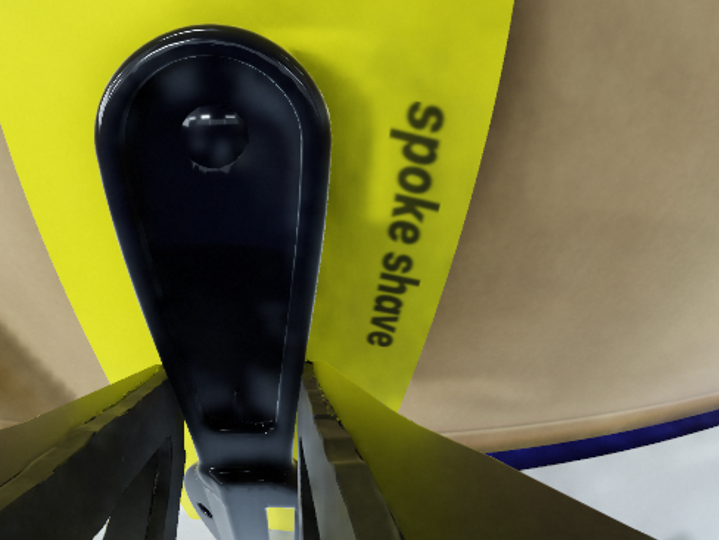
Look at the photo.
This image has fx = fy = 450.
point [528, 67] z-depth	6.8 cm
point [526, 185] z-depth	9.0 cm
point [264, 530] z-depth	8.5 cm
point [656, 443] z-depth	24.3 cm
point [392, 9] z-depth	5.2 cm
